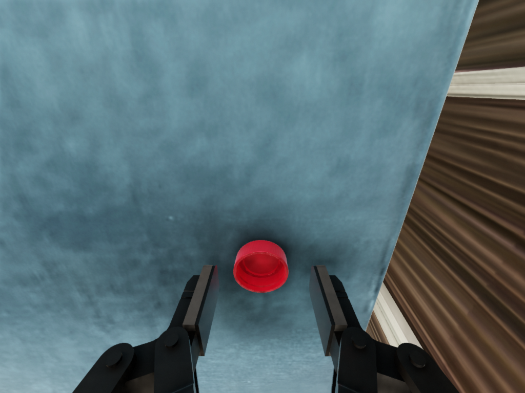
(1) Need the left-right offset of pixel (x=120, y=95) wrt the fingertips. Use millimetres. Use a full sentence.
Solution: The lateral offset of pixel (x=120, y=95) from the gripper fingertips is 67 millimetres left.
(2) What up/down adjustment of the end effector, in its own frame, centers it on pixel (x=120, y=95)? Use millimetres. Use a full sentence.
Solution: The gripper's vertical error to pixel (x=120, y=95), expressed in its own frame, is 96 millimetres up.
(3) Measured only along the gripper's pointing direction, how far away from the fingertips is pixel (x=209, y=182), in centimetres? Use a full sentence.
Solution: The along-axis distance from the fingertips to pixel (x=209, y=182) works out to 1.9 centimetres.
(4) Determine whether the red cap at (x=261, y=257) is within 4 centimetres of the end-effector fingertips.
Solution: yes
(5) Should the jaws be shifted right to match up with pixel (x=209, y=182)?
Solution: no
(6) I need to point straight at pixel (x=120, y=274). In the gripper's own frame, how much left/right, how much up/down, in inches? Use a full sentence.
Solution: To line the gripper up with pixel (x=120, y=274) in its own frame, it should move 3.8 inches left and 0.6 inches down.
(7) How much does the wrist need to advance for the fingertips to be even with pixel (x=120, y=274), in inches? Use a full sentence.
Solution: The forward distance from the fingertips along the approach axis to pixel (x=120, y=274) is 0.8 inches.
